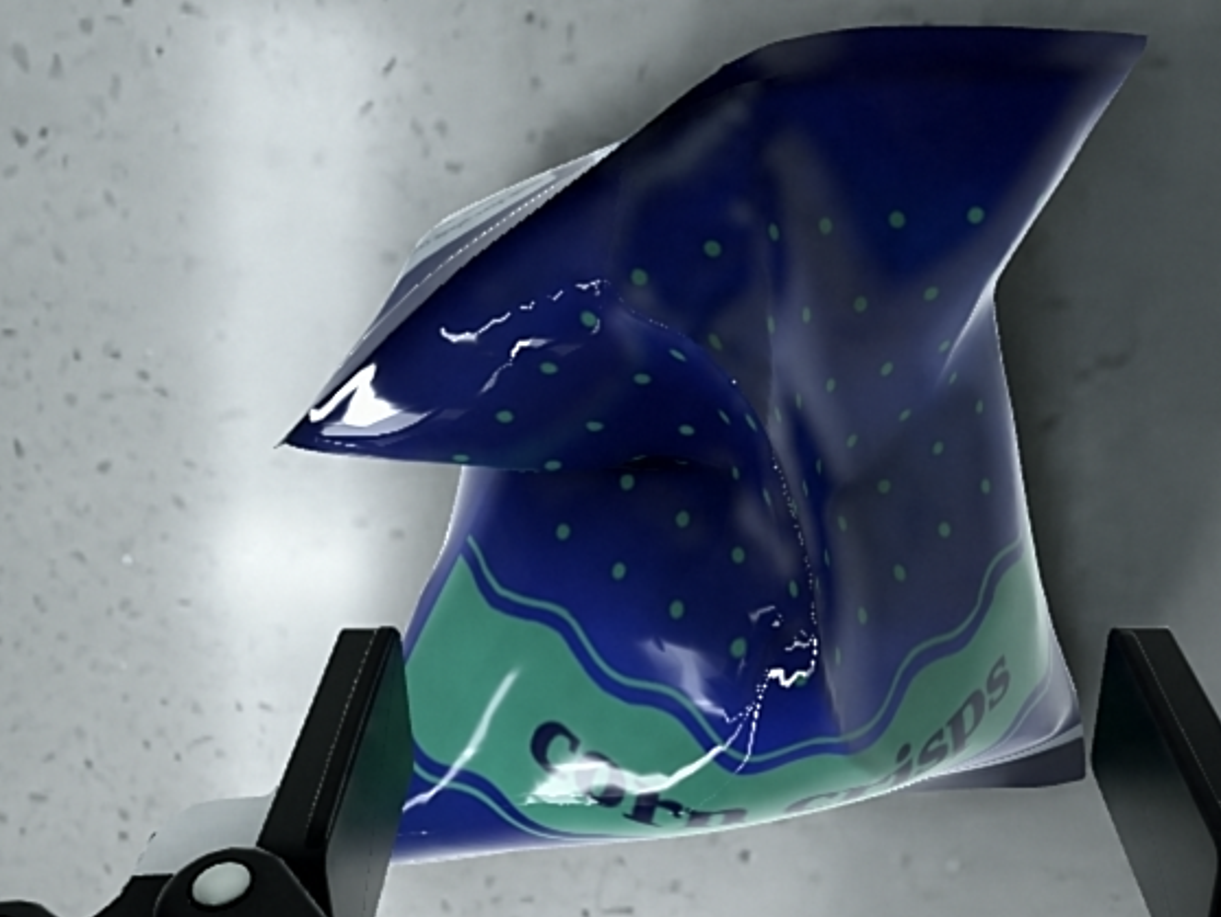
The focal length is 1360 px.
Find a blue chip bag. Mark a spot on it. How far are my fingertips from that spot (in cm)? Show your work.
Where the fingertips would meet: pixel (750, 629), depth ≈ 17.9 cm
Blue chip bag: pixel (742, 346), depth ≈ 17.5 cm
Forward = object depth − fingertip depth = 17.5 − 17.9 = -0.4 cm
Right of the fingertips ≈ -0.1 cm
Down from the fingertips ≈ -3.7 cm
Distance = √(forward² + right² + down²) = √((-0.4)² + (-0.1)² + (-3.7)²) = 3.7 cm
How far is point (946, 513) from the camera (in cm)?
20.8
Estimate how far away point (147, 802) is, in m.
0.258
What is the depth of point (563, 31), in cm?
23.3
